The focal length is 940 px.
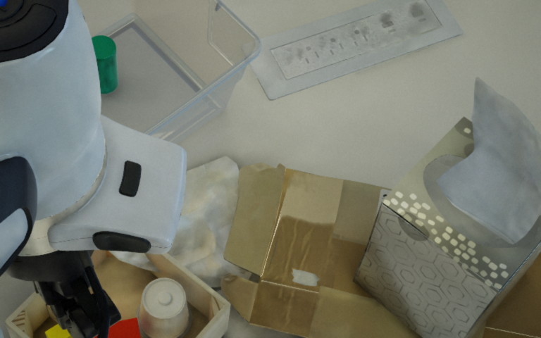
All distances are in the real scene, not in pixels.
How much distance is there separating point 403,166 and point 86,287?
42.4cm

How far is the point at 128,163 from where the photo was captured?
0.526m

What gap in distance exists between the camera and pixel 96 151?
0.496 metres

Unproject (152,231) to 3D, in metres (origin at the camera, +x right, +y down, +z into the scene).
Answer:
(-0.065, 0.034, 0.517)

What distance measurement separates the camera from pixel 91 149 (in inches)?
19.23

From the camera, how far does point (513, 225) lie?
695 millimetres

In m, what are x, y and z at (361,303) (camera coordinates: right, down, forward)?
(0.077, 0.115, 0.805)

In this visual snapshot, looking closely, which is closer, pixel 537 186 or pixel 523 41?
pixel 537 186

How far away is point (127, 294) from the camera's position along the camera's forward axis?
2.763ft

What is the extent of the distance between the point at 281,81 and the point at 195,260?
8.84 inches

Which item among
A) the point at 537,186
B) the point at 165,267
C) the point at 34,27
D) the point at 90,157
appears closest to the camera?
the point at 34,27

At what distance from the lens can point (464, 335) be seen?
746mm

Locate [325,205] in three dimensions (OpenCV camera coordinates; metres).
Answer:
(0.050, 0.033, 0.851)

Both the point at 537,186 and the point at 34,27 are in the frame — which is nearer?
the point at 34,27

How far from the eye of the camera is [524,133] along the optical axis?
663 millimetres

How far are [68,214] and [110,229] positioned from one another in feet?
0.078

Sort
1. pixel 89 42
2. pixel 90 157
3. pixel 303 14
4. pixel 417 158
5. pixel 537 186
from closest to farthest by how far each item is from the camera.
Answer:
pixel 89 42
pixel 90 157
pixel 537 186
pixel 417 158
pixel 303 14

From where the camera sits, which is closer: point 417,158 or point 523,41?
point 417,158

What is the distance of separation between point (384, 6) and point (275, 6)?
0.395 ft

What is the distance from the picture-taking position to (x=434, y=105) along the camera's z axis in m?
0.973

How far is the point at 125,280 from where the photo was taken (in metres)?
0.848

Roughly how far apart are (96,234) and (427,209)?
0.948ft

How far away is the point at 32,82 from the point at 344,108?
594mm
